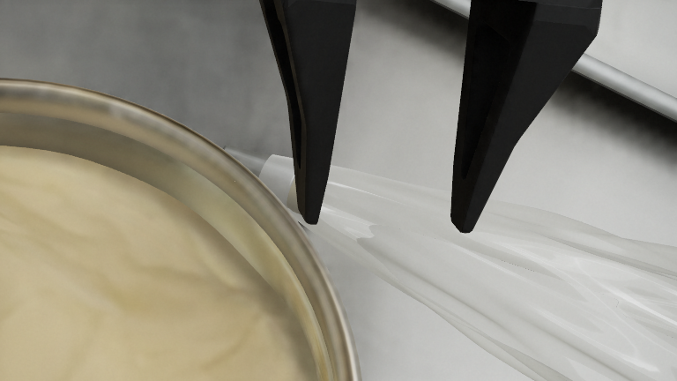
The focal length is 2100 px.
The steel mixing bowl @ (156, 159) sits 67.4cm from the camera.
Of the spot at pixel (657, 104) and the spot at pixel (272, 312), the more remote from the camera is the spot at pixel (657, 104).
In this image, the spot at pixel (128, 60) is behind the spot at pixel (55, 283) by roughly 18.3cm.
